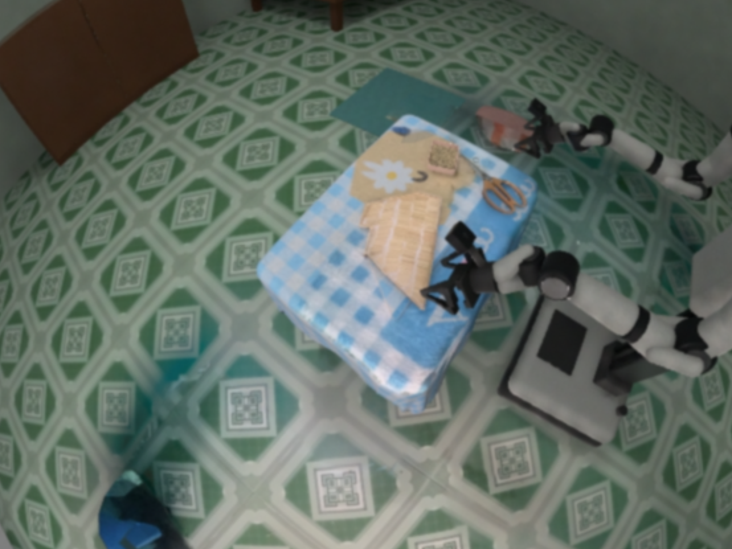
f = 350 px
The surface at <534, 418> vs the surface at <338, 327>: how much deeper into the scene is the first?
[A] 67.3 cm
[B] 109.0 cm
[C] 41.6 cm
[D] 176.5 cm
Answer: [C] 41.6 cm
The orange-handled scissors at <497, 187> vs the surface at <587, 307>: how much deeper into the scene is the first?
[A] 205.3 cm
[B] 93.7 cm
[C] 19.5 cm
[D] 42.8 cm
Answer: [D] 42.8 cm
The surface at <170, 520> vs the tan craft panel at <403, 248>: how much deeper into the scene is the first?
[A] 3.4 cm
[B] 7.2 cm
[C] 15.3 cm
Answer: [C] 15.3 cm
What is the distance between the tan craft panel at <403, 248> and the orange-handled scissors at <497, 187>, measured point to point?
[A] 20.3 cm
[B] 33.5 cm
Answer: [B] 33.5 cm
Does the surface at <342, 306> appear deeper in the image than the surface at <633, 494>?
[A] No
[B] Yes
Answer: [A] No
